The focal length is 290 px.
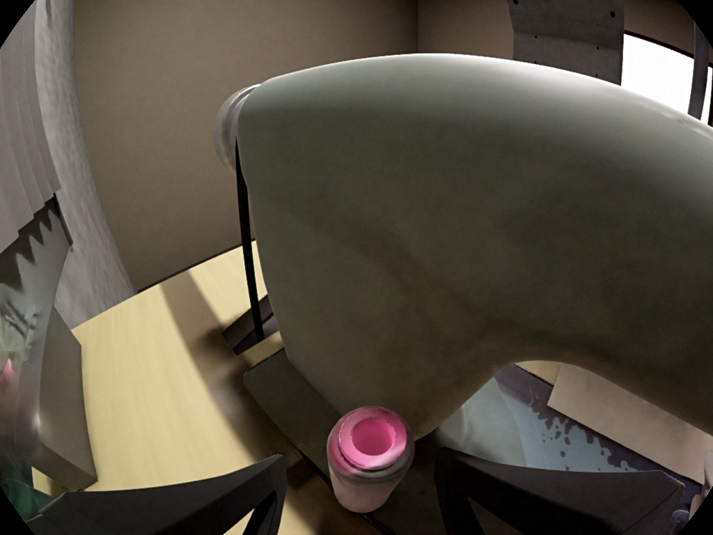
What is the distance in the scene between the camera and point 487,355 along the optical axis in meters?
0.08

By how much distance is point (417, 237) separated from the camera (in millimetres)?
79

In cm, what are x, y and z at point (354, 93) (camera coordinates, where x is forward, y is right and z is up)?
(8.3, -0.1, 5.7)

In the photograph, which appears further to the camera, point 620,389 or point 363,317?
point 620,389

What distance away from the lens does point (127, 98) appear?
3.583ft

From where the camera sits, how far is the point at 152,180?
1443 millimetres

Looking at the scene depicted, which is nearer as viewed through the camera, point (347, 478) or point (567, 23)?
point (347, 478)

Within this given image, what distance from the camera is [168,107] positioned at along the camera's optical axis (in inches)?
51.51

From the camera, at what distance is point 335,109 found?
89 mm

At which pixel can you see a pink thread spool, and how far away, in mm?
(366,469), 76 mm

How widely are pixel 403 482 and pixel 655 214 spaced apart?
0.20 meters

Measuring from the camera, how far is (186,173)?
1596 millimetres

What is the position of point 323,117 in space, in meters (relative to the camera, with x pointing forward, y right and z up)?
(0.094, -0.012, 0.054)

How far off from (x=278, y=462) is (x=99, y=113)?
195.8 centimetres

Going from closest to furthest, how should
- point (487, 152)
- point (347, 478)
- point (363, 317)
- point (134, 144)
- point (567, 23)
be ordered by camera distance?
point (487, 152)
point (347, 478)
point (363, 317)
point (567, 23)
point (134, 144)

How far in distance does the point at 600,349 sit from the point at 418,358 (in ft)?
0.22

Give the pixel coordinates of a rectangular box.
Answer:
[56, 367]

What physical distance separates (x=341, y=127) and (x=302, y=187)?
0.04 meters

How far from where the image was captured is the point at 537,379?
21.5 centimetres
